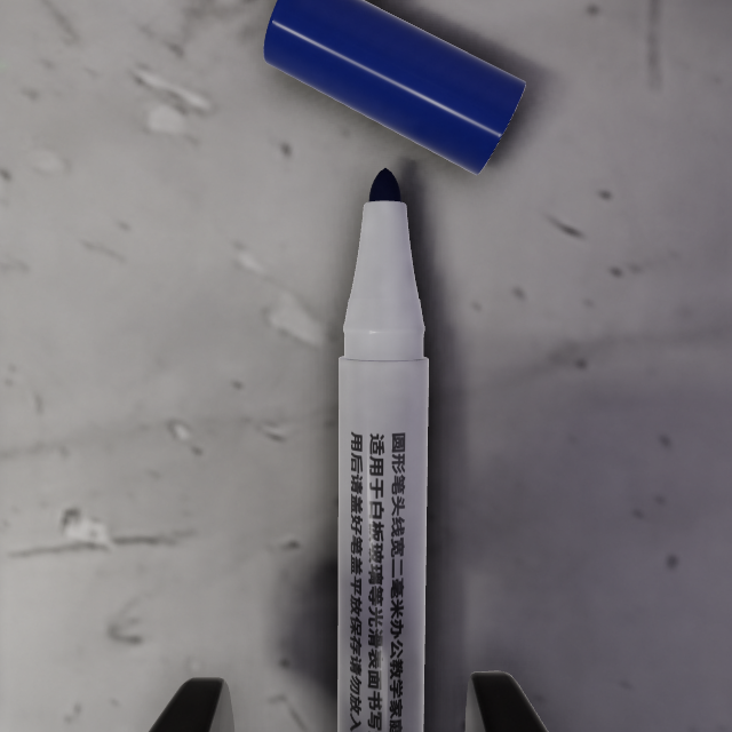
> hey which is further back, point (649, 604) or the blue pen cap at (341, 46)
Options: the blue pen cap at (341, 46) | point (649, 604)
point (649, 604)
> Along the viewing direction, how far away is point (426, 711)?
Options: 202 mm | 115 mm
115 mm
> Guess how far point (551, 657) is from the lens.
Options: 55 mm | 114 mm | 80 mm | 39 mm
114 mm
> What is the distance between the camera and point (64, 461)?
Options: 59 mm | 110 mm
110 mm
> How far away does point (20, 181) sit from the point where this was shot?
Options: 212 mm | 150 mm | 106 mm | 300 mm
106 mm
